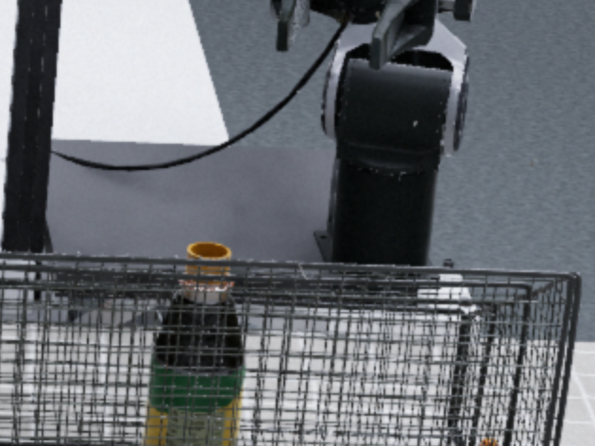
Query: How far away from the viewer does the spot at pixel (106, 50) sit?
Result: 2.47 m
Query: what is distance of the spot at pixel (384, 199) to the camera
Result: 1.96 m
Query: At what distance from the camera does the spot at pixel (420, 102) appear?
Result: 1.94 m
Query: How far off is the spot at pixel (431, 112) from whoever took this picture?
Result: 1.94 m
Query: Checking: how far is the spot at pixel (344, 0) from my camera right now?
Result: 1.73 m
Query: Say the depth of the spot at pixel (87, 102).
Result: 2.34 m
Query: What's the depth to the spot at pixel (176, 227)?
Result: 2.04 m
